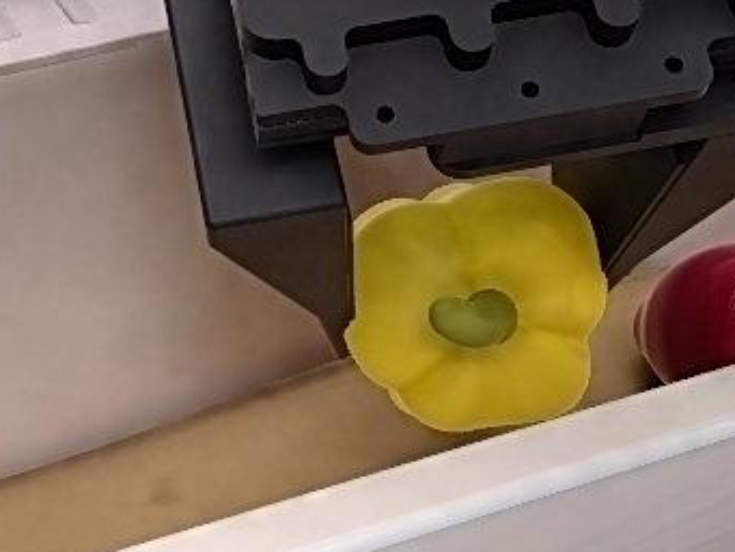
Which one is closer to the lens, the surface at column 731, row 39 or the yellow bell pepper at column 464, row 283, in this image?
the surface at column 731, row 39
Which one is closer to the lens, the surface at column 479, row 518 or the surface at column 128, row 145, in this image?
the surface at column 479, row 518
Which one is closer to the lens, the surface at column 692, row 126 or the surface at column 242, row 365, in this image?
the surface at column 692, row 126
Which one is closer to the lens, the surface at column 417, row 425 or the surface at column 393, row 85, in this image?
the surface at column 393, row 85
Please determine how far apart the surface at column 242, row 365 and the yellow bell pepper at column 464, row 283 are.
about 111 millimetres
